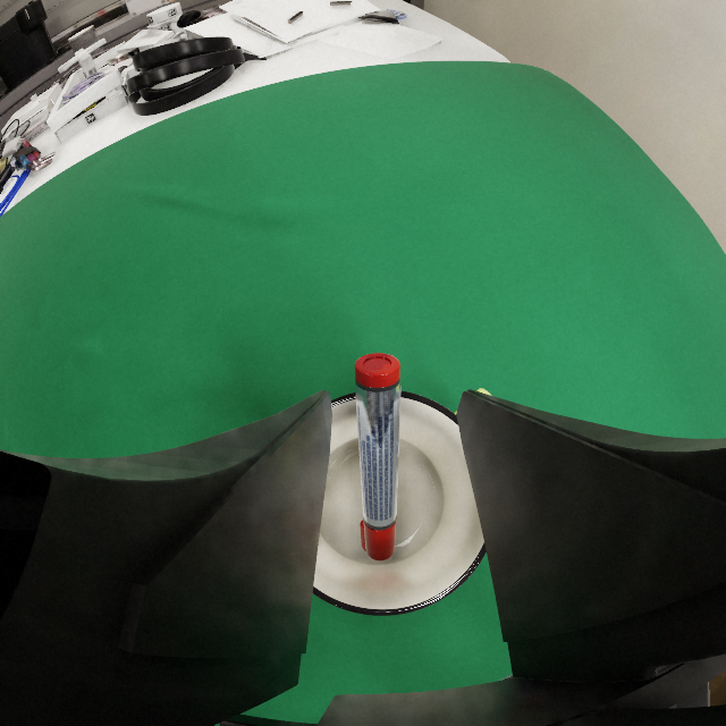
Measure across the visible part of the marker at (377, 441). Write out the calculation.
Real size: about 1.6 cm
Edges: (358, 441), (399, 441)
Apparent size = 399 - 358 = 41 px
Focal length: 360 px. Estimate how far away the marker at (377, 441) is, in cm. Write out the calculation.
Distance = focal length * real size / apparent size = 360 * 1.6 / 41 = 14.0 cm
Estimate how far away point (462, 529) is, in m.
0.150
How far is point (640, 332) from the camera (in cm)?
26.0
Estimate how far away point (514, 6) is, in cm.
81.2
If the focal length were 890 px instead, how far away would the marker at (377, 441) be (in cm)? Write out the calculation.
Distance = focal length * real size / apparent size = 890 * 1.6 / 41 = 34.7 cm
